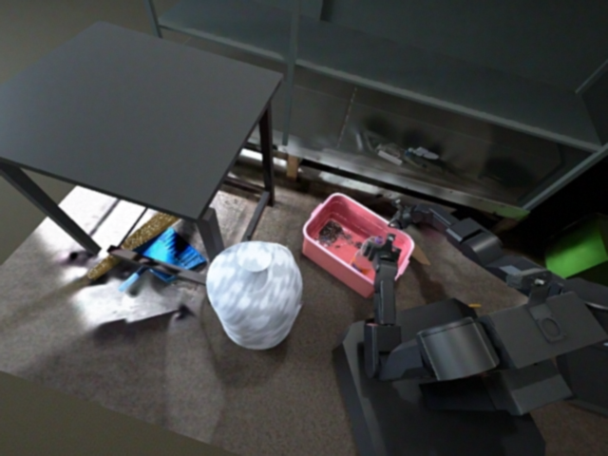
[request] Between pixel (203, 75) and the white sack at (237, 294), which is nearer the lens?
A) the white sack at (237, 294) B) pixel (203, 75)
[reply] A
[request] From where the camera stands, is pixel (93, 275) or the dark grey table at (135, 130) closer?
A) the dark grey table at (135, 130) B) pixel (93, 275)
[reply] A
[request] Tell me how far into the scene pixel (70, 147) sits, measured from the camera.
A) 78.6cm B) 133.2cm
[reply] A
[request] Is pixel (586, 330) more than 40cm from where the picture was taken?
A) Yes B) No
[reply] A
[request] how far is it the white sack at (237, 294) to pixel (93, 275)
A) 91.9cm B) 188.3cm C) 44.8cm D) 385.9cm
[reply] A
